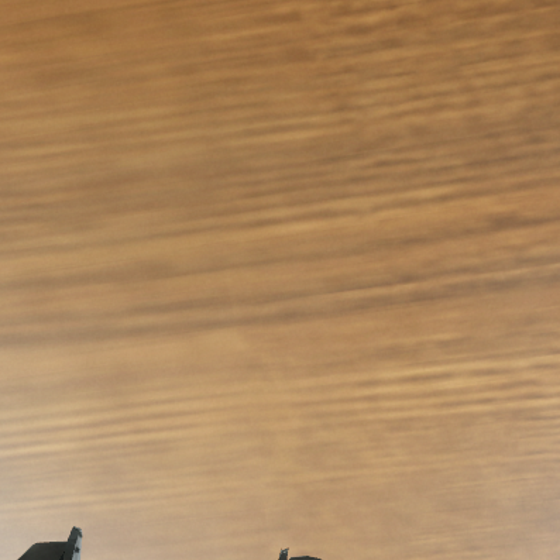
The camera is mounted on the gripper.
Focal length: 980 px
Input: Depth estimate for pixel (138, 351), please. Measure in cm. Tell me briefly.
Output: I'd say 19.7 cm.
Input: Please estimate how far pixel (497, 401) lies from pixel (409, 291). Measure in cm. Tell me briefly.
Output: 2.8 cm
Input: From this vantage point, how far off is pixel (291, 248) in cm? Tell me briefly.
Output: Maybe 19.3 cm.
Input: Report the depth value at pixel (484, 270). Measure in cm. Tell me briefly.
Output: Roughly 19.3 cm.
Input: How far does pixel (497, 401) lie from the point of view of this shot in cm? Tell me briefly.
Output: I'd say 19.9 cm.
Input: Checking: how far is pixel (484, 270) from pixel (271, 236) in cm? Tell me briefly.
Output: About 4.2 cm apart.
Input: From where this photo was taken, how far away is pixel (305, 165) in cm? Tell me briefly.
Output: About 18.9 cm.
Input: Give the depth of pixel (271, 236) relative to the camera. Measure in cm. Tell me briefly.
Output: About 19.2 cm.
